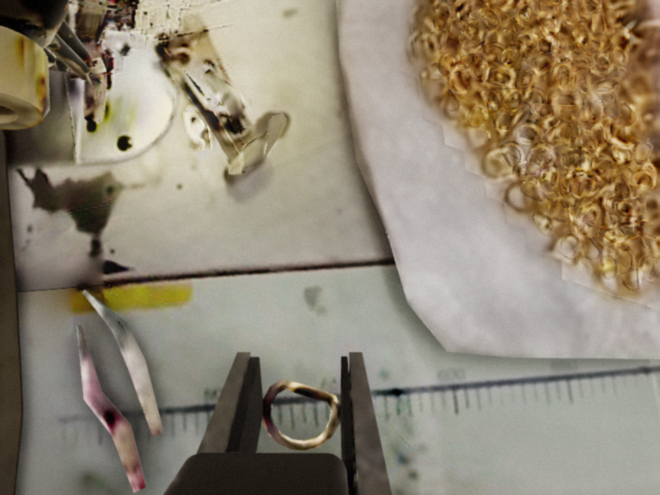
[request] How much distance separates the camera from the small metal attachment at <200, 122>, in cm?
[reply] The small metal attachment at <200, 122> lies at roughly 20.7 cm from the camera.
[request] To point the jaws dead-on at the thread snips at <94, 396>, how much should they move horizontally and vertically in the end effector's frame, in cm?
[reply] Aligning the claw with the thread snips at <94, 396> in the tool frame takes 8.7 cm left and 3.1 cm down.
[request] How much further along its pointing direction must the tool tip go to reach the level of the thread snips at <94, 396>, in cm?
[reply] The fingertips would come level with the thread snips at <94, 396> after a forward move of 2.8 cm.
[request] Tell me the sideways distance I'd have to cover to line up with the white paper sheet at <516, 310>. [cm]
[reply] The left/right gap between the gripper fingers and the white paper sheet at <516, 310> measures 8.8 cm right.
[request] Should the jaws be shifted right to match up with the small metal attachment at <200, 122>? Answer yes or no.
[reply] no
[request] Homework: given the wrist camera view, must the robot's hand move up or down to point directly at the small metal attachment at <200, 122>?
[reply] To line up on the small metal attachment at <200, 122>, the camera view shows the gripper should go up.
